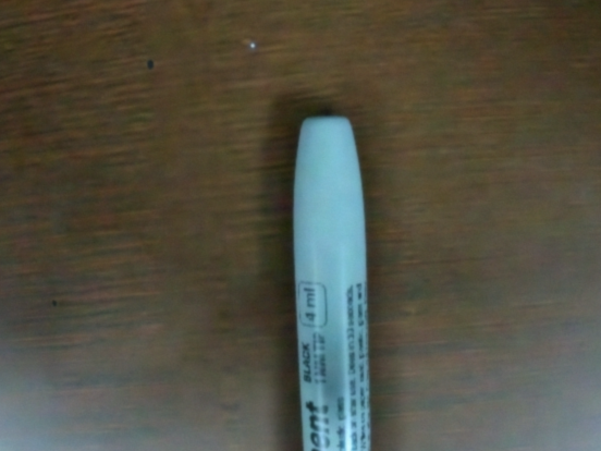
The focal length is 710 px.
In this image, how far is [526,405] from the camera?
0.392ft

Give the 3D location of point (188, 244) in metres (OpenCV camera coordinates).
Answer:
(-0.019, 0.003, 0.122)

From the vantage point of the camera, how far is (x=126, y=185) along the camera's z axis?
0.122 metres

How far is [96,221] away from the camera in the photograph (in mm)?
123

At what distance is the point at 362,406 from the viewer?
0.113 meters

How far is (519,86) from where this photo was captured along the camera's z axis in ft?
0.376

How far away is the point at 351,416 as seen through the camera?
111mm

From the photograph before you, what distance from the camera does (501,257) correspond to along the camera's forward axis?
118 mm

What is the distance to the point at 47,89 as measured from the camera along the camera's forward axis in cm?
12.2

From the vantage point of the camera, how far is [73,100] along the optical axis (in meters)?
0.122

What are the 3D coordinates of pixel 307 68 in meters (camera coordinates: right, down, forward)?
(0.001, -0.026, 0.118)
